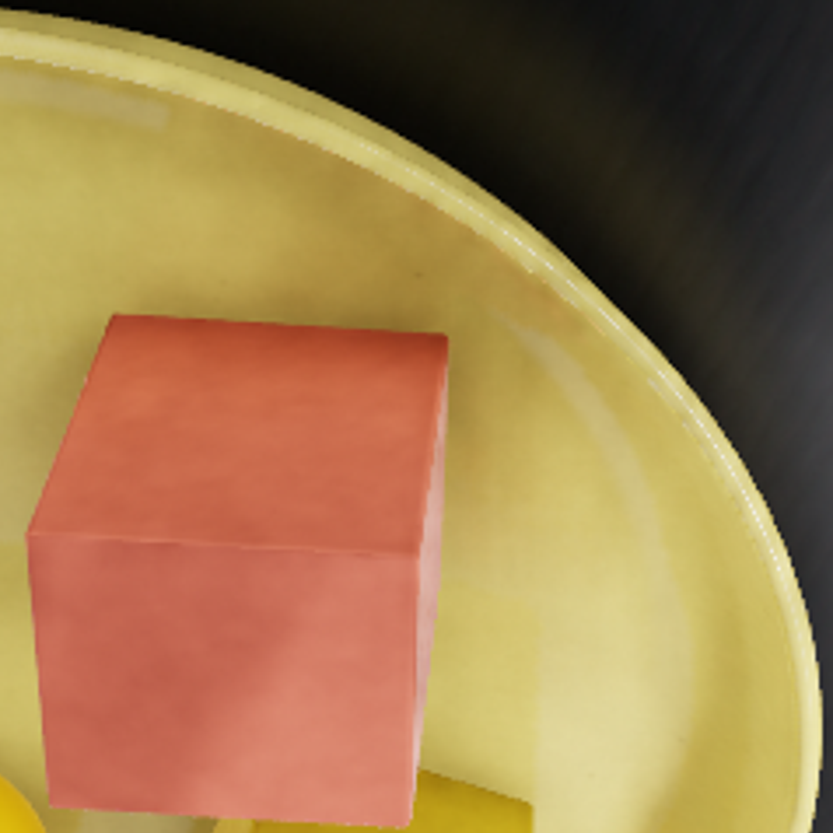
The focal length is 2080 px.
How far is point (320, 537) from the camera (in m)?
0.188
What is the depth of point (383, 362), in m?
0.212
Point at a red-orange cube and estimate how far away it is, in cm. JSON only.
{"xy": [162, 544], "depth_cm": 18.6}
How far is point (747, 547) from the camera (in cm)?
22.1
